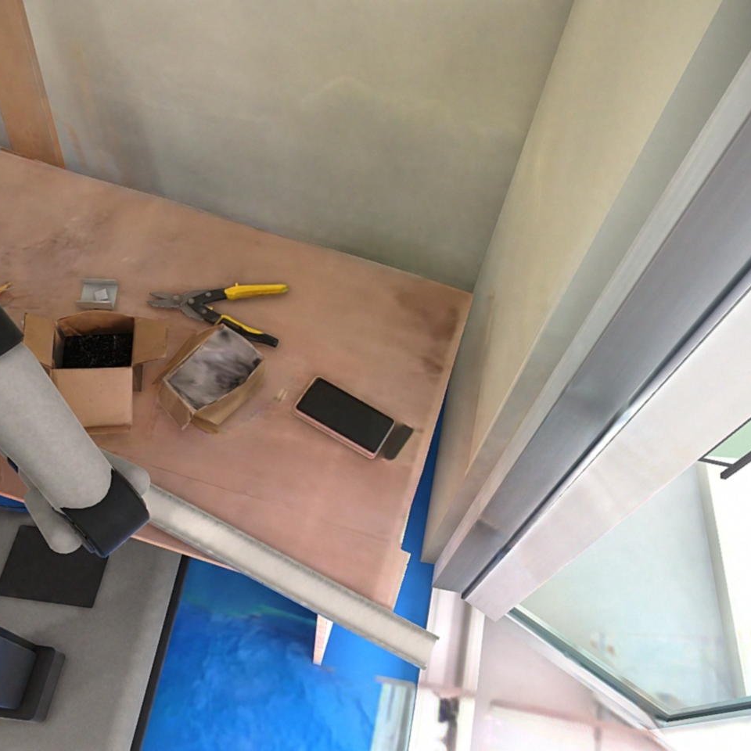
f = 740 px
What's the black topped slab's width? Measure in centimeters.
7.8 centimeters
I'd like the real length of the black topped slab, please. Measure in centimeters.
15.9 centimeters
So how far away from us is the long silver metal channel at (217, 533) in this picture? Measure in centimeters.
111.6 centimeters
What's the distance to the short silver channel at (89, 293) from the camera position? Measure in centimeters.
128.6 centimeters
